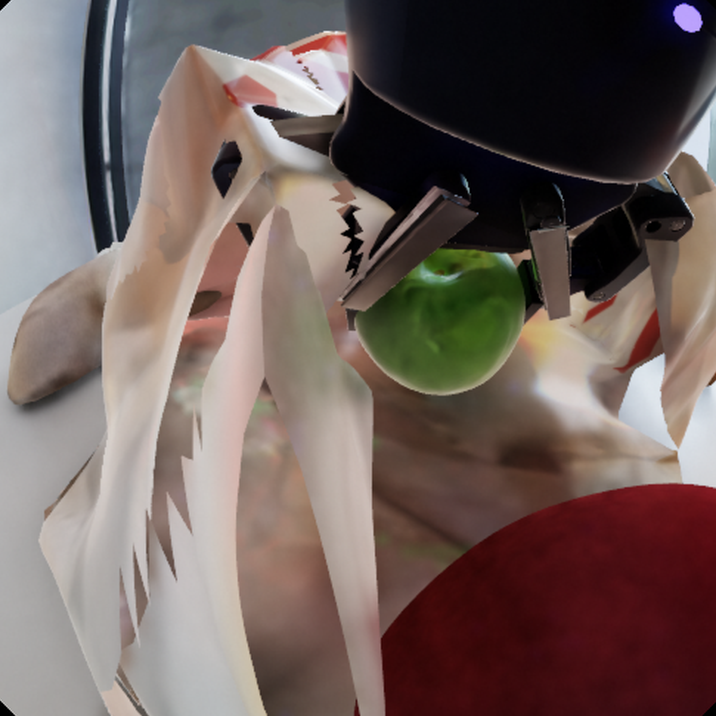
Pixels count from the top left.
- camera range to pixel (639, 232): 0.074 meters
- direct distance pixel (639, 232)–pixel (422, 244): 0.070 meters
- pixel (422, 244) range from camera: 0.082 meters
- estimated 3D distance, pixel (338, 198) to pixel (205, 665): 0.295 meters
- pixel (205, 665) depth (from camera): 0.013 meters
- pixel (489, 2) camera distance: 0.021 meters
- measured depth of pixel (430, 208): 0.072 meters
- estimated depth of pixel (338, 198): 0.266 meters
